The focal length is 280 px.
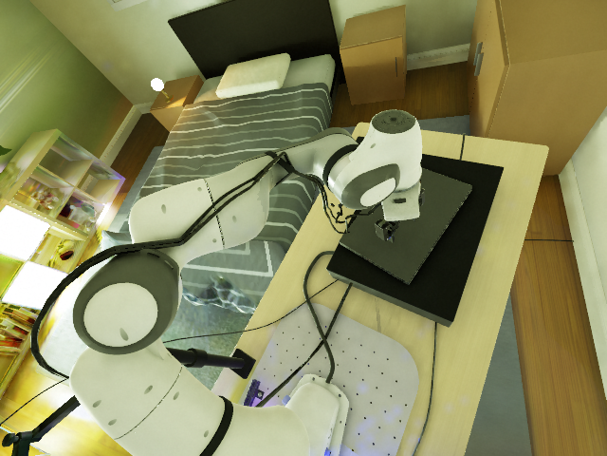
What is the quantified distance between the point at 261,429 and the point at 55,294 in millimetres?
323

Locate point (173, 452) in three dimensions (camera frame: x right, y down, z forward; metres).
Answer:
(-0.166, 0.286, 0.361)

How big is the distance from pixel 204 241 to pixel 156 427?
0.237 meters

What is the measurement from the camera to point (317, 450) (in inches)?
24.61

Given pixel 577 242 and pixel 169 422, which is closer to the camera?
pixel 169 422

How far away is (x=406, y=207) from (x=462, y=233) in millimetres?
335

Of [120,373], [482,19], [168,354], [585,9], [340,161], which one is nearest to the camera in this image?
[120,373]

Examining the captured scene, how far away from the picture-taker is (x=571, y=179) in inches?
62.10

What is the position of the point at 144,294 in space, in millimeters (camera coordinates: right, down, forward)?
(-172, 71, 307)

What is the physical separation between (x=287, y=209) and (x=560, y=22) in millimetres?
1522

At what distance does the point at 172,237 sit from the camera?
367 millimetres

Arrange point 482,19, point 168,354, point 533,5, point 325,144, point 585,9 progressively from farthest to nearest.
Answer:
point 482,19, point 533,5, point 585,9, point 325,144, point 168,354

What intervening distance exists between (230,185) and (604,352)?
1.768 meters

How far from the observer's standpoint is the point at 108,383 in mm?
341

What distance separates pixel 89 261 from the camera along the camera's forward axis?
0.309 metres

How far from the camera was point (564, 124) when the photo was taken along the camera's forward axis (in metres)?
1.395

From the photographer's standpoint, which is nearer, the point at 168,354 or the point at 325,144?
the point at 168,354

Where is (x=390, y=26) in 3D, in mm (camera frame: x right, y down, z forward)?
(626, -1454, 2046)

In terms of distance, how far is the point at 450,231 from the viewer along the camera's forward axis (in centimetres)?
78.3

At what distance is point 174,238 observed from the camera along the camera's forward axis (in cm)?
35.6

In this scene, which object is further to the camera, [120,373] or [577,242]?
[577,242]

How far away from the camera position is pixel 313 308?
2.900ft

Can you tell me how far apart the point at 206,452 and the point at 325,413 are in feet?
1.227
